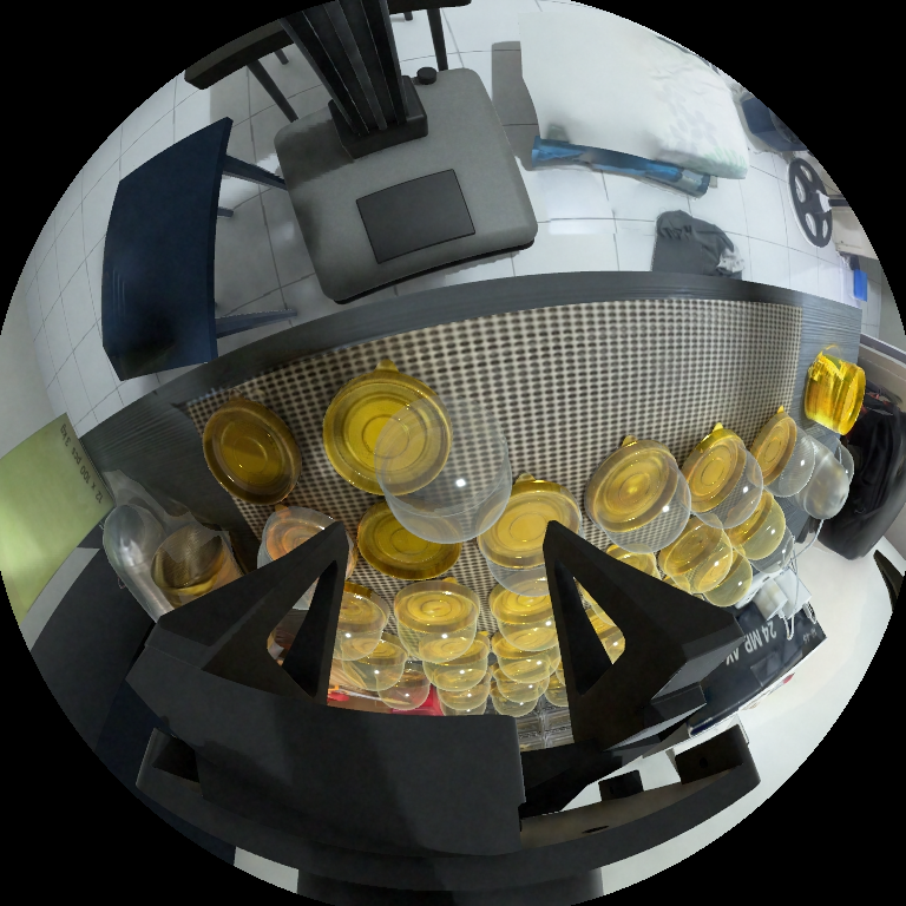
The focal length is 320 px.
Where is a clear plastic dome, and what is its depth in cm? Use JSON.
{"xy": [444, 463], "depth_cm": 12.3}
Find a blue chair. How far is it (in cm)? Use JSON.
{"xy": [175, 260], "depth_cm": 31.0}
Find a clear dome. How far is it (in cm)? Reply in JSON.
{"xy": [432, 614], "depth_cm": 20.2}
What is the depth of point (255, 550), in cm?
21.3
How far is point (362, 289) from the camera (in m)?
0.587
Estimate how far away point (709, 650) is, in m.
0.037
